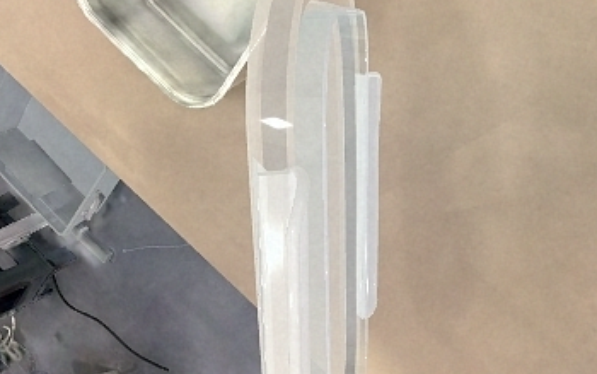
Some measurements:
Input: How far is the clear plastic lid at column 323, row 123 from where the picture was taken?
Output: about 9.8 cm
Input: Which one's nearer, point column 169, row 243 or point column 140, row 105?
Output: point column 140, row 105
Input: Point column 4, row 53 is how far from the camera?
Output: about 46.0 cm
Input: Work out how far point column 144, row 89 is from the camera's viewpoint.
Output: about 40.5 cm
